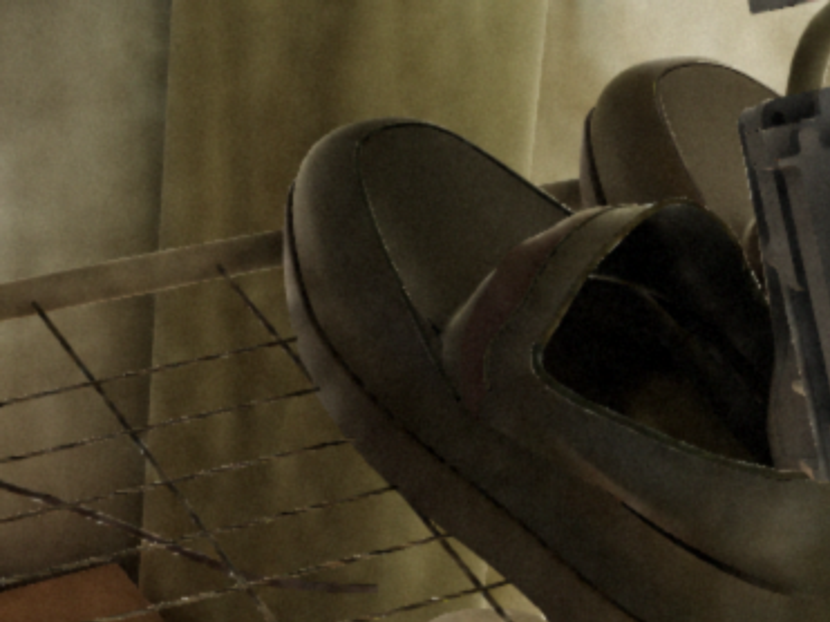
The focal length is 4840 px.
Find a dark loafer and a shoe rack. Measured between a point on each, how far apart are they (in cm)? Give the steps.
Dark loafer: pixel (553, 345), depth ≈ 152.6 cm
Shoe rack: pixel (262, 251), depth ≈ 159.4 cm
Offset in the image plane ≈ 10.5 cm
Depth offset = 159.4 − 152.6 = 6.8 cm
Distance = √(offset in the image plane² + depth offset²) = √(10.5² + 6.8²) = 12.5 cm
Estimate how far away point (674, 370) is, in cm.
152.2
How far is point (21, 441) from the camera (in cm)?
192.1
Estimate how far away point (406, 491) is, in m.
1.49
